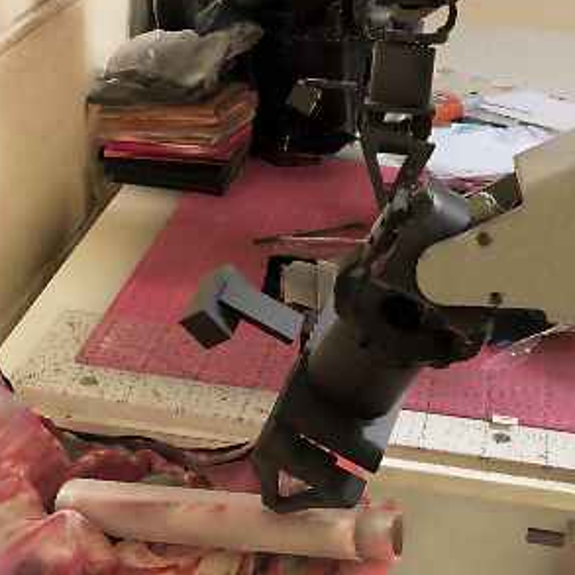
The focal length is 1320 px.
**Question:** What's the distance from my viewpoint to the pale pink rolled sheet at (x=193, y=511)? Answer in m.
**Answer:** 0.89 meters.

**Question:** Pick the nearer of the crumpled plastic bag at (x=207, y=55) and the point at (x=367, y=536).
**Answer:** The point at (x=367, y=536).

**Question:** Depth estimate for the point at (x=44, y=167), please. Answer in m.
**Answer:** 1.41 meters.

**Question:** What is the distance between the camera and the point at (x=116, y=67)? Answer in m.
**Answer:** 1.53 meters.

